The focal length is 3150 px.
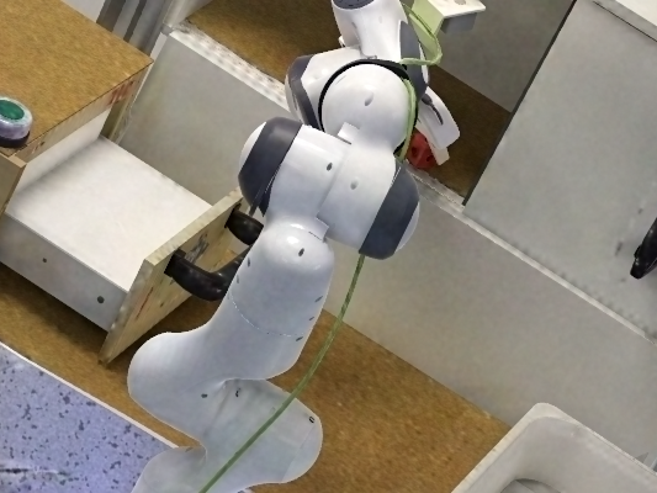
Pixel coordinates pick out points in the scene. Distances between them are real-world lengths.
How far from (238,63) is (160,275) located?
0.422 m

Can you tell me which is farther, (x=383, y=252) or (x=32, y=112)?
(x=32, y=112)

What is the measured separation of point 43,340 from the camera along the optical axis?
13.282 feet

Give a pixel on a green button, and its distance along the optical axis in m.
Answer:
(6,105), 3.974 m

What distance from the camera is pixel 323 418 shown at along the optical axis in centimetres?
416.3

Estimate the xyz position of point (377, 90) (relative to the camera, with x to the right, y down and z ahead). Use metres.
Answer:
(0.057, -0.182, 3.670)

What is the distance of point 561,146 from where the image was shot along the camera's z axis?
4.163m

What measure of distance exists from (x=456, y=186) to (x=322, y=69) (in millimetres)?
394

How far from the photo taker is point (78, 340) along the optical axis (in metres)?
4.080

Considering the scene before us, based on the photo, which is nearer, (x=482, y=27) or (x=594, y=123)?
(x=594, y=123)

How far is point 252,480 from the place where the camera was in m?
3.791

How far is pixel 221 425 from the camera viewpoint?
3.756 m

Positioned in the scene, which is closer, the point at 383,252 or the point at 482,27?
the point at 383,252

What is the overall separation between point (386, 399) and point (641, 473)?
358mm

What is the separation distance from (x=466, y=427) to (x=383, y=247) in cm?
70.9

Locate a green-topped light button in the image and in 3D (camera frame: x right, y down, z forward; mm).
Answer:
(9,130), at (-400, -146, 3952)

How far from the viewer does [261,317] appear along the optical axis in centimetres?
363.3

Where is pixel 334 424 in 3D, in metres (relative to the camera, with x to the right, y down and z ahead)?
(0.008, 0.235, 4.162)

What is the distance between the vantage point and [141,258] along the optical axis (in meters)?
4.100
